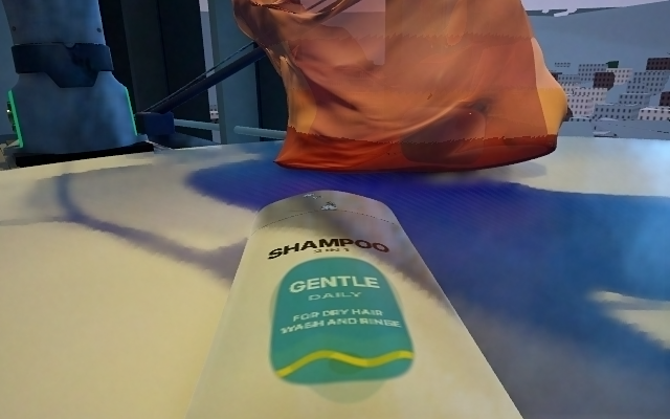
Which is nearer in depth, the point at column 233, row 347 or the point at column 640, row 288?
the point at column 233, row 347
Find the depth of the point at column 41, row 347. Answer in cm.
11.2 cm
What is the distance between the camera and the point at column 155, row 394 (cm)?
9.5 cm
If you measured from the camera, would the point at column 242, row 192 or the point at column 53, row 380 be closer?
the point at column 53, row 380
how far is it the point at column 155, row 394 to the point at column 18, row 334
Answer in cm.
5.1 cm
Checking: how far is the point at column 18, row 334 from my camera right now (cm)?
11.8 cm
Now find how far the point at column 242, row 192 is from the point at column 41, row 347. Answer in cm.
15.6 cm
